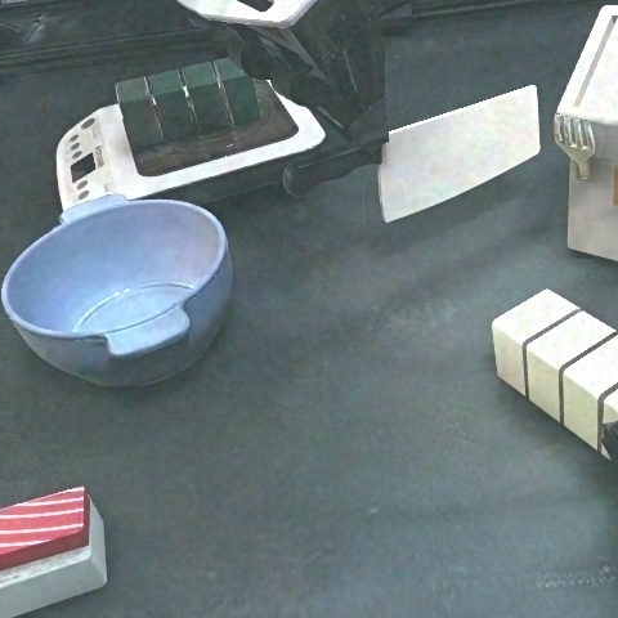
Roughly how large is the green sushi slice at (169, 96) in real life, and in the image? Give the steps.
Actual span ≈ 4.9 cm
Edge pixels: (162, 72), (182, 138)
Span in pixels = sqrt((182 - 162)^2 + (138 - 72)^2) = 69 px
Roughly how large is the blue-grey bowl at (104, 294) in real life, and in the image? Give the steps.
Actual span ≈ 12.0 cm
Edge pixels: (52, 365), (204, 209)
Span in pixels = sqrt((204 - 52)^2 + (365 - 209)^2) = 218 px
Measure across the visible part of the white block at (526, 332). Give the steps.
Actual span ≈ 4.9 cm
Edge pixels: (500, 377), (551, 291)
Span in pixels = sqrt((551 - 500)^2 + (377 - 291)^2) = 100 px
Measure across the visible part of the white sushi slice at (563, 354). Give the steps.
Actual span ≈ 4.9 cm
Edge pixels: (534, 402), (588, 314)
Span in pixels = sqrt((588 - 534)^2 + (402 - 314)^2) = 103 px
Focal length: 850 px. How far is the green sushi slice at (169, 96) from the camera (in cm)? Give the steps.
Distance from the camera = focal length * actual span / span in pixels = 850 * 4.9 / 69 = 60.4 cm
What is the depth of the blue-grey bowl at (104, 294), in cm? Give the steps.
Distance from the camera = focal length * actual span / span in pixels = 850 * 12.0 / 218 = 46.8 cm
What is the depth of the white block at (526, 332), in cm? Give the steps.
Distance from the camera = focal length * actual span / span in pixels = 850 * 4.9 / 100 = 41.6 cm
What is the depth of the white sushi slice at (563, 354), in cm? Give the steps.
Distance from the camera = focal length * actual span / span in pixels = 850 * 4.9 / 103 = 40.4 cm
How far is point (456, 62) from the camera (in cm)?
72.1
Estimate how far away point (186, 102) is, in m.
0.579
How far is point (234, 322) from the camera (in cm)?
48.5
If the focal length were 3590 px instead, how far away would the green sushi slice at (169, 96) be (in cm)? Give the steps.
Distance from the camera = focal length * actual span / span in pixels = 3590 * 4.9 / 69 = 254.9 cm
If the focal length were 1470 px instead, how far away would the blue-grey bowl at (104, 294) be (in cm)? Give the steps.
Distance from the camera = focal length * actual span / span in pixels = 1470 * 12.0 / 218 = 80.9 cm
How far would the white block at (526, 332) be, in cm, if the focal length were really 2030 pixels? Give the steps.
Distance from the camera = focal length * actual span / span in pixels = 2030 * 4.9 / 100 = 99.5 cm
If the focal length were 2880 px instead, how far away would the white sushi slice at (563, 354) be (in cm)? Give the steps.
Distance from the camera = focal length * actual span / span in pixels = 2880 * 4.9 / 103 = 137.0 cm
